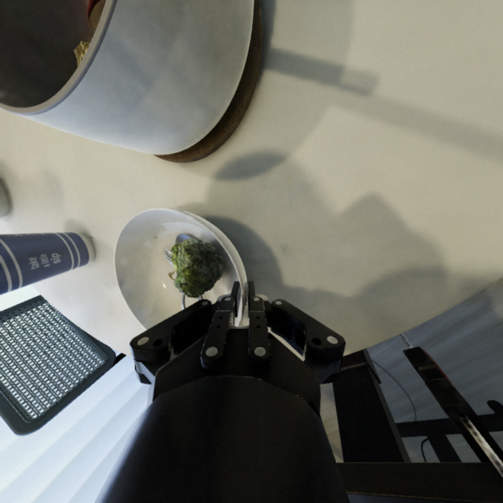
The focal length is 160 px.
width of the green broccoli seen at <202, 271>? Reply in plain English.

The green broccoli seen at <202, 271> measures 7.0 centimetres across.

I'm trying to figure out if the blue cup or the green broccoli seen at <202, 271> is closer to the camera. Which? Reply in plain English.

For the blue cup versus the green broccoli seen at <202, 271>, closer to the camera is the green broccoli.

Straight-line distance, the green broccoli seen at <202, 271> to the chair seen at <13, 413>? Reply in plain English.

The distance of the green broccoli seen at <202, 271> from the chair seen at <13, 413> is about 89.2 centimetres.

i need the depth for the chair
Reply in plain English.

From the viewpoint of this photo, the chair is 49.8 centimetres away.

